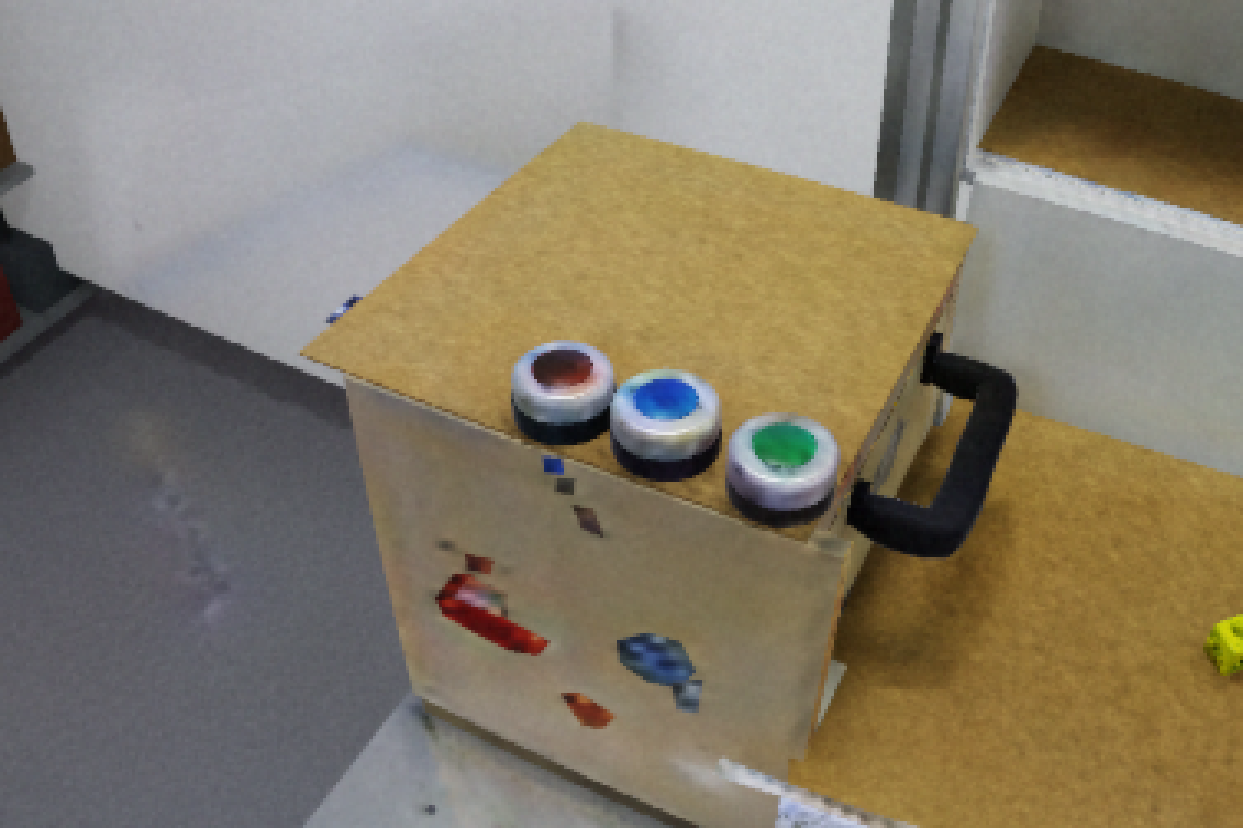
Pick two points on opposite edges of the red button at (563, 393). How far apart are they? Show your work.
Physical span ~ 7.3 cm
Edges: (563, 340), (563, 445)
Apparent span = 445 - 340 = 105 px
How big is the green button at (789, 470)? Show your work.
Physical span ~ 6.7 cm
Edges: (725, 470), (836, 470)
Apparent span = 836 - 725 = 111 px
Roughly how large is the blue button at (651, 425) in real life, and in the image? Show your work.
Physical span ~ 7.0 cm
Edges: (610, 425), (722, 425)
Apparent span = 722 - 610 = 112 px
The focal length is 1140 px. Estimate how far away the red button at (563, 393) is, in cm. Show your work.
Depth = focal length * physical span / apparent span = 1140 * 7.3 / 105 = 79.3 cm
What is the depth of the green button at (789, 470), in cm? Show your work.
Depth = focal length * physical span / apparent span = 1140 * 6.7 / 111 = 68.8 cm
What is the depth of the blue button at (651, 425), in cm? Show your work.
Depth = focal length * physical span / apparent span = 1140 * 7.0 / 112 = 71.2 cm
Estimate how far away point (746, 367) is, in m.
0.806
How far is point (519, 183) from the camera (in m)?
1.022
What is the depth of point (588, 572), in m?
0.794
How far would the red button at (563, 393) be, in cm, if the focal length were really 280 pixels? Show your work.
Depth = focal length * physical span / apparent span = 280 * 7.3 / 105 = 19.5 cm
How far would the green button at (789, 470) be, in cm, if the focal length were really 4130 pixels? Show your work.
Depth = focal length * physical span / apparent span = 4130 * 6.7 / 111 = 249.3 cm
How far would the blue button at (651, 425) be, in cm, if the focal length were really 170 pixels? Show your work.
Depth = focal length * physical span / apparent span = 170 * 7.0 / 112 = 10.6 cm
